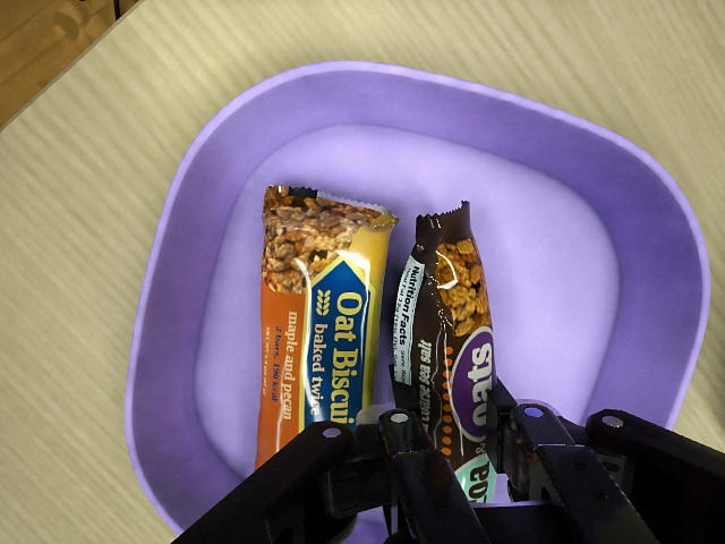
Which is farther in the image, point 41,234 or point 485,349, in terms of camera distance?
point 41,234

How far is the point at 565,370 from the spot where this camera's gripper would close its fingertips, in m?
0.06

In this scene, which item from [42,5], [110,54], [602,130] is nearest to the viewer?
[602,130]

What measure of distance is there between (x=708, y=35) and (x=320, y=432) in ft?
0.63

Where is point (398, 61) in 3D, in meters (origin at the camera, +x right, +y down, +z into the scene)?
(0.013, -0.076, 0.163)

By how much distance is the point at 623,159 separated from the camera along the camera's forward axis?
0.14 m

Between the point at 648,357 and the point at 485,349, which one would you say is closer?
the point at 485,349

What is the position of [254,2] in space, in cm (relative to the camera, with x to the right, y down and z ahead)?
(-3.8, -9.5, 15.9)

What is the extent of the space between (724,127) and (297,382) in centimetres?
18.3

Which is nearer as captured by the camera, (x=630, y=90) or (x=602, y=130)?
(x=602, y=130)

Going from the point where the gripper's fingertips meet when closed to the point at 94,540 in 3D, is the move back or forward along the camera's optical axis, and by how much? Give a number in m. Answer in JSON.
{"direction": "forward", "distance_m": 0.027}

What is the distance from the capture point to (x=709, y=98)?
16.6cm

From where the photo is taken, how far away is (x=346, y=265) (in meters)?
0.15

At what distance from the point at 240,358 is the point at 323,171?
79 millimetres

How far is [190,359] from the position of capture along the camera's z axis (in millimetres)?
173

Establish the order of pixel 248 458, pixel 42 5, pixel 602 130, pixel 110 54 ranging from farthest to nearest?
pixel 42 5 > pixel 248 458 > pixel 110 54 > pixel 602 130

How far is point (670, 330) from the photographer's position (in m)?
0.16

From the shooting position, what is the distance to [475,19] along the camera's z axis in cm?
16.1

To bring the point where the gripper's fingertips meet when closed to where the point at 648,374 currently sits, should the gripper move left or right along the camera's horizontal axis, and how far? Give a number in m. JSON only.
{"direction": "right", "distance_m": 0.075}

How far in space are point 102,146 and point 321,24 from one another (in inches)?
3.63

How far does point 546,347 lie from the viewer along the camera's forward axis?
0.18 metres

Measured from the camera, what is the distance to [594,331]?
6.96 inches

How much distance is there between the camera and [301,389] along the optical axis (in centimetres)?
15.1

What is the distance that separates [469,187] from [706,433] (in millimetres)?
146

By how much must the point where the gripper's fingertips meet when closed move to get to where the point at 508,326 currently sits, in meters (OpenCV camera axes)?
(0.029, -0.022, 0.008)

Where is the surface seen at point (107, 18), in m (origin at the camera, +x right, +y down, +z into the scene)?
(-0.467, -0.463, 0.821)

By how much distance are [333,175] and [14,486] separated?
0.613ft
